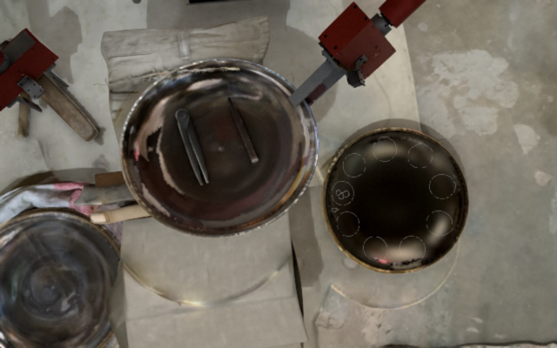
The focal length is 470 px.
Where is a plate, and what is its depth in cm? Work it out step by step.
Pixel: (265, 189)
Edge pixels: (119, 148), (318, 148)
Apparent span = 318 − 119 = 199 px
Actual span ≈ 32.5 cm
Depth = focal length × actual span ÷ apparent span = 470 × 32.5 ÷ 199 = 76.8 cm
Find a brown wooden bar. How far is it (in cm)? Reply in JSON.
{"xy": [83, 125], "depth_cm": 106.9}
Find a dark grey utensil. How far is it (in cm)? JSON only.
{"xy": [189, 136], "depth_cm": 80.3}
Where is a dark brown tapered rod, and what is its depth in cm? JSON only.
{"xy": [249, 147], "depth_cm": 79.5}
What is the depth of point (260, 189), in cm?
77.3
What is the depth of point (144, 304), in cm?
81.6
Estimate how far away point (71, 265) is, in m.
1.002
